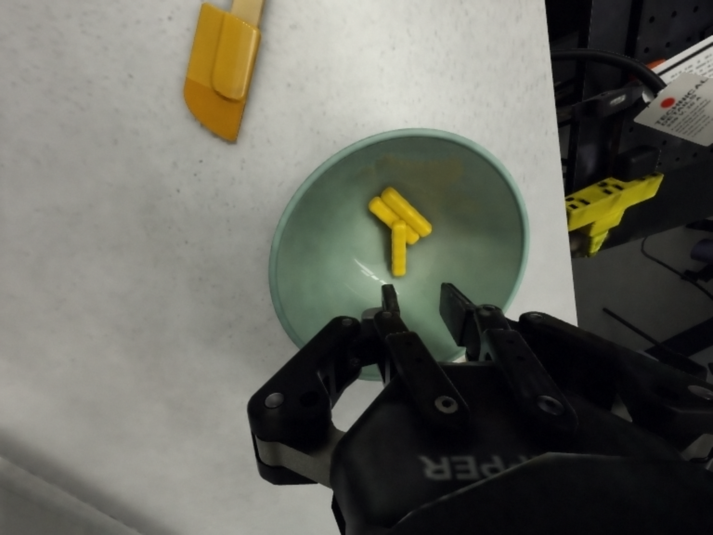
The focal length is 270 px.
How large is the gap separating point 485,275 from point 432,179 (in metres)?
0.083

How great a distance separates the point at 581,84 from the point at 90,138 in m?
0.456

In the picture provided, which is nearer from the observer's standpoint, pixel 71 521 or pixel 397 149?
pixel 397 149

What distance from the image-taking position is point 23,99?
0.173 metres

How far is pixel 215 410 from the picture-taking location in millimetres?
292

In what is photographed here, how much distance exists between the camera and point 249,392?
11.46 inches

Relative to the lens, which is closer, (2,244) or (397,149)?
(397,149)

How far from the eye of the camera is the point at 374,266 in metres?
0.253

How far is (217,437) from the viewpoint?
1.008ft

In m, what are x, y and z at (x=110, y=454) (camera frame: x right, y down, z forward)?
(-0.261, 0.198, 0.289)

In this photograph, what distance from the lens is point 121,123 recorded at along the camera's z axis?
0.186 metres

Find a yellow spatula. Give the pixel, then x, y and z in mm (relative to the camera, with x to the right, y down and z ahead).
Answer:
[226,79], at (-85, -124, 181)

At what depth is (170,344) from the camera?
25.4 centimetres

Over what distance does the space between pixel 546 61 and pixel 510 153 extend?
7.0cm

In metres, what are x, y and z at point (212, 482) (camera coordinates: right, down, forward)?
(-0.175, 0.261, 0.332)

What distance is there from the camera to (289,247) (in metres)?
0.174

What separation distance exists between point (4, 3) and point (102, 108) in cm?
6.1

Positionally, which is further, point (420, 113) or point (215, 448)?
point (215, 448)
